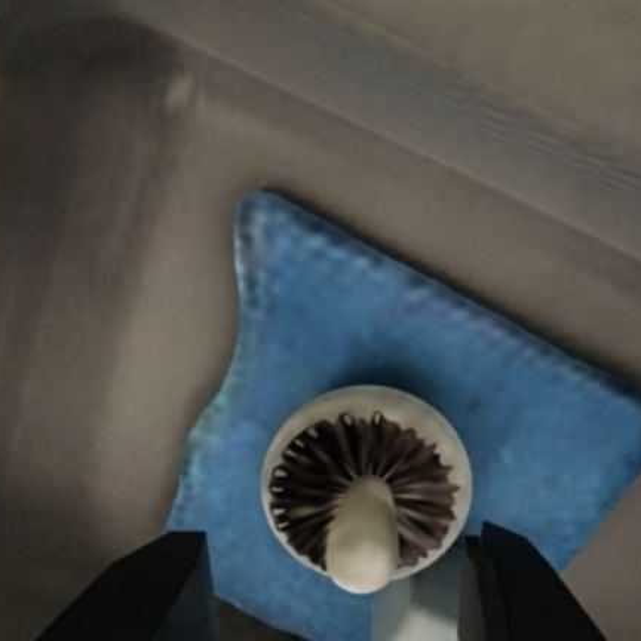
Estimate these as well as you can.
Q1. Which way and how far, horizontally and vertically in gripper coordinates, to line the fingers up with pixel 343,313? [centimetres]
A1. left by 0.2 centimetres, up by 3.4 centimetres

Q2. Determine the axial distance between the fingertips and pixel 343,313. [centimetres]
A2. 4.1 centimetres

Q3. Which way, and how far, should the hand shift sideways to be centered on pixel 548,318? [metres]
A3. right by 0.047 metres

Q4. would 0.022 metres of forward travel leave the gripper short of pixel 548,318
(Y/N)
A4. Y

